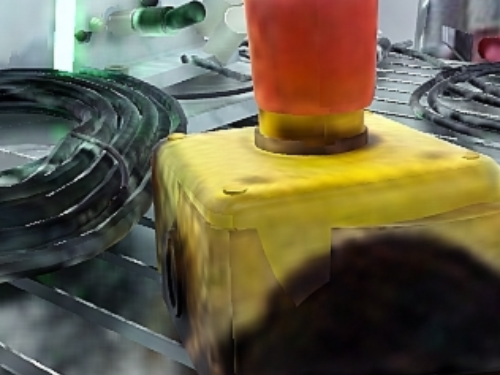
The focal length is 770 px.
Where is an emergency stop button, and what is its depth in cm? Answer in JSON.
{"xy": [394, 258], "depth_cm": 18.0}
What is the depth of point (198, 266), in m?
0.18
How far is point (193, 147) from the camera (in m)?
0.22
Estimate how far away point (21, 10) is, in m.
0.37
